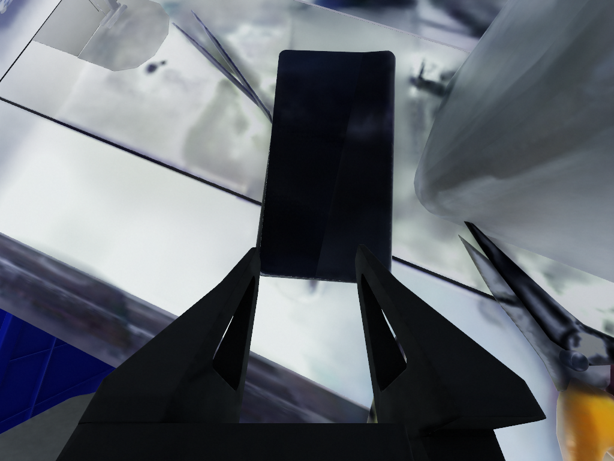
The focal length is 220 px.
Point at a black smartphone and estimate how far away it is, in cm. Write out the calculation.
Location: (323, 163)
Edges: (266, 164), (393, 167)
Apparent size = √((393 − 266)² + (167 − 164)²) = 127 px
Real size ≈ 8.5 cm
Distance = focal length × real size / apparent size = 220 × 8.5 / 127 = 14.7 cm
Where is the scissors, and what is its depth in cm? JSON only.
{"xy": [592, 412], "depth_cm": 11.6}
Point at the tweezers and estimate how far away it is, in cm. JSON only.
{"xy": [250, 92], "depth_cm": 16.6}
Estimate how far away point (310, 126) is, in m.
0.16
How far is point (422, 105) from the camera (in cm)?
16.9
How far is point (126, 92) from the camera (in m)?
0.18
